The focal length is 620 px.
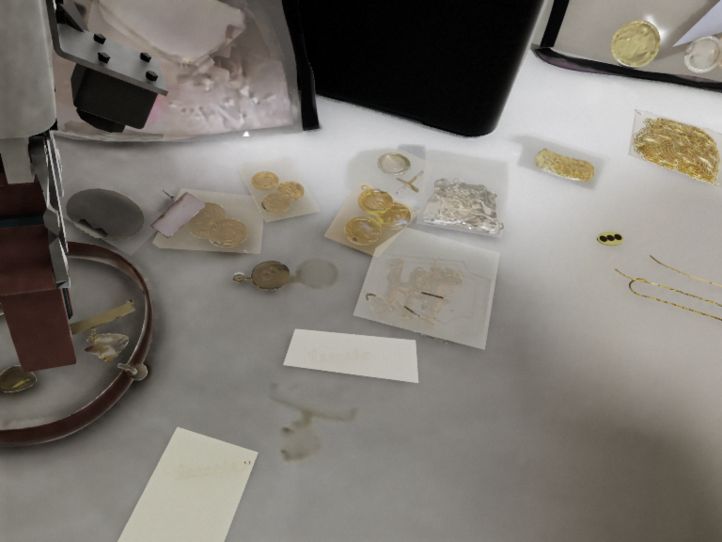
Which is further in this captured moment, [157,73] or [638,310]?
[638,310]

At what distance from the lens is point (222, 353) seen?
1.020 ft

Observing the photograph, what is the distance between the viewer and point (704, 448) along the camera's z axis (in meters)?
0.29

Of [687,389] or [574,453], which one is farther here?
[687,389]

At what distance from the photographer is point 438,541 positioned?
0.26m

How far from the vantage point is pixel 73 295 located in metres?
0.33

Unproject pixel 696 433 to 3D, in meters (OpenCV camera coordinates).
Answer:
(0.161, 0.078, 0.298)

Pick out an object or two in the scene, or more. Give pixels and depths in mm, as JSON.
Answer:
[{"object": "pale yellow rectangle", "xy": [174, 493], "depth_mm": 262}, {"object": "gold bar pendant", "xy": [108, 342], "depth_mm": 279}, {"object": "reddish-brown choker", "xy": [101, 401], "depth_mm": 278}]

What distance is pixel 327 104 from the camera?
0.46 metres

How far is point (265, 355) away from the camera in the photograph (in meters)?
0.31

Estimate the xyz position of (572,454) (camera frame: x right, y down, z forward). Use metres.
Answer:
(0.098, 0.085, 0.287)

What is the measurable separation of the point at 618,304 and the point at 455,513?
0.16 metres

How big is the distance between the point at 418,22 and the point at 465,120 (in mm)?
75

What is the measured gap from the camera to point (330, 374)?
12.07 inches

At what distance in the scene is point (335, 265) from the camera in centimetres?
35.4

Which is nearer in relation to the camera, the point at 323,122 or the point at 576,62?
the point at 323,122

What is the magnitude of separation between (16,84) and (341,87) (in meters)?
0.30

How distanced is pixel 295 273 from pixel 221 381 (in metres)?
0.08
